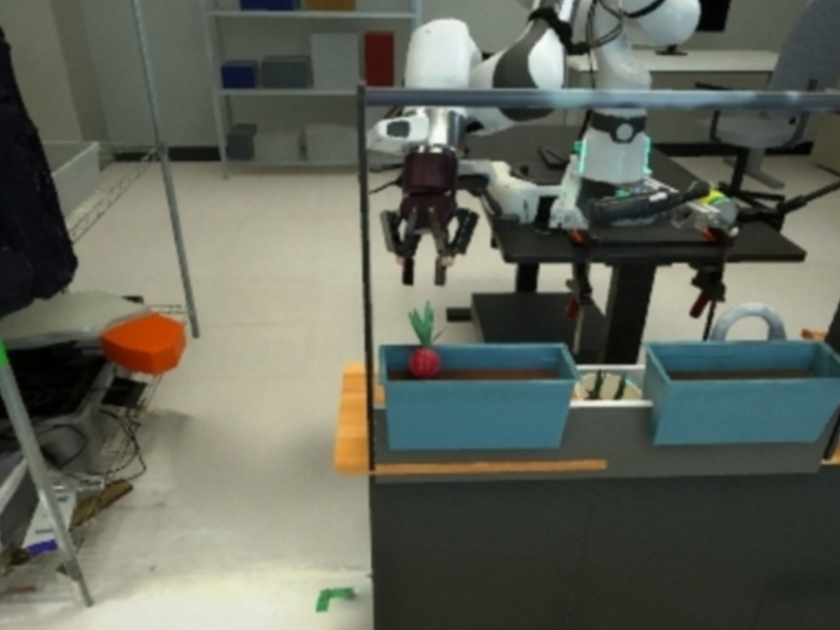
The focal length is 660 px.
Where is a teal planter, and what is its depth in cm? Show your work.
Pixel: (774, 385)
Edge pixels: (752, 340), (752, 442)
Apparent size = 442 - 340 = 102 px
Physical size ≈ 14.2 cm
Depth = focal length × physical size / apparent size = 660 × 14.2 / 102 = 91.9 cm
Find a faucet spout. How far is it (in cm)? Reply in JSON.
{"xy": [717, 334], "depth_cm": 95.3}
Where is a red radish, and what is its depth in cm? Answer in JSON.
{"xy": [429, 363], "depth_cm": 88.4}
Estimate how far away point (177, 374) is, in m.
2.20
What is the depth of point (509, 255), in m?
1.27
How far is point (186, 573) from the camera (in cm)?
149.0
